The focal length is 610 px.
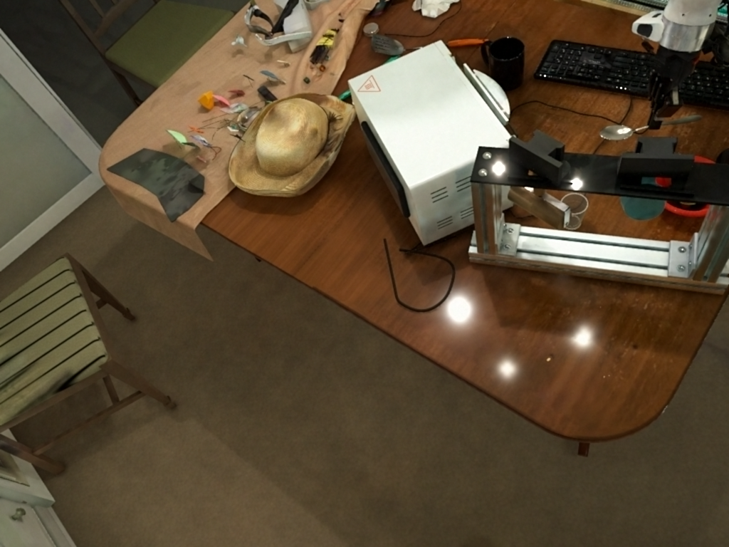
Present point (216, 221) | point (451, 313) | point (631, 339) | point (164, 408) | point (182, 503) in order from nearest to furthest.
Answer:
point (631, 339) < point (451, 313) < point (216, 221) < point (182, 503) < point (164, 408)

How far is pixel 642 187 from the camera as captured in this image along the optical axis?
3.093 ft

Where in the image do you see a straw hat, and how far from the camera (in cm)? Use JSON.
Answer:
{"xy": [289, 124], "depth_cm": 139.0}

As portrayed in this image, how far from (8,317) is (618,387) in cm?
176.2

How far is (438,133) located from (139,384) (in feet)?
4.191

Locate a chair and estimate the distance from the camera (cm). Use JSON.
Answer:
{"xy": [60, 339], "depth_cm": 180.8}

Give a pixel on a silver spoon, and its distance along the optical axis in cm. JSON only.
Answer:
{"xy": [621, 129], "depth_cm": 127.1}

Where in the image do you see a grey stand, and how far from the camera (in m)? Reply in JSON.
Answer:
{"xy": [693, 271], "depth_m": 1.068}

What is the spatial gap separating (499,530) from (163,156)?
1.373m

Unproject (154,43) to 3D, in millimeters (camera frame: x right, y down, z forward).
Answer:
(-855, -934, 2471)

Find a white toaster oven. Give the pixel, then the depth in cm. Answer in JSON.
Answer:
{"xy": [433, 100], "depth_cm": 122.9}

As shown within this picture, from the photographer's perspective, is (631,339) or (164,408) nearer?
(631,339)

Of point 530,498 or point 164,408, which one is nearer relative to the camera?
point 530,498

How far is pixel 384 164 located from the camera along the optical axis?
1.231 metres

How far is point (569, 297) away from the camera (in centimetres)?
117.0

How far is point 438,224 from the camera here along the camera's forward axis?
1.225 m

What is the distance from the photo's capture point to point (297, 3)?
169.7 centimetres

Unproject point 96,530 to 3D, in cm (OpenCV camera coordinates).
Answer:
(-86.0, 82.5, 194.9)

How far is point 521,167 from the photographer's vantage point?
1.020m

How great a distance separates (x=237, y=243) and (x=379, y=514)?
3.048 feet

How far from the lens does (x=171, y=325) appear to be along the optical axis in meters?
2.295

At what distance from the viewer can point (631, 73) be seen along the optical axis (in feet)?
4.576
